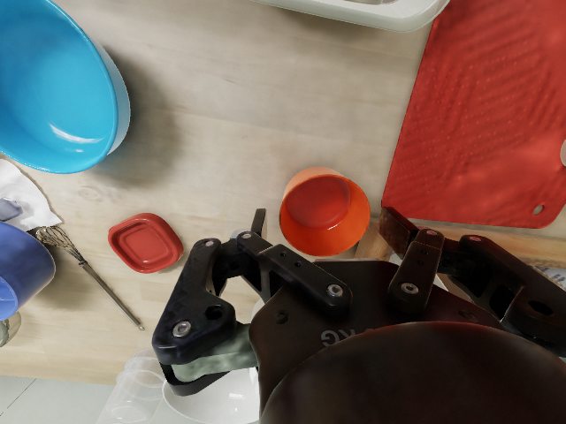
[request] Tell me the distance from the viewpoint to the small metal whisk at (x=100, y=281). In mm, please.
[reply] I'd estimate 257mm.
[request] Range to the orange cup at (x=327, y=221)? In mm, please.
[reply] The camera is 214mm from the orange cup at (x=327, y=221).
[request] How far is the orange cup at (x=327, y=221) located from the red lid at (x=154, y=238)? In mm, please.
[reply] roughly 188mm
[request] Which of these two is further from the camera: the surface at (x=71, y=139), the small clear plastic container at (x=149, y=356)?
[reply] That's the small clear plastic container at (x=149, y=356).
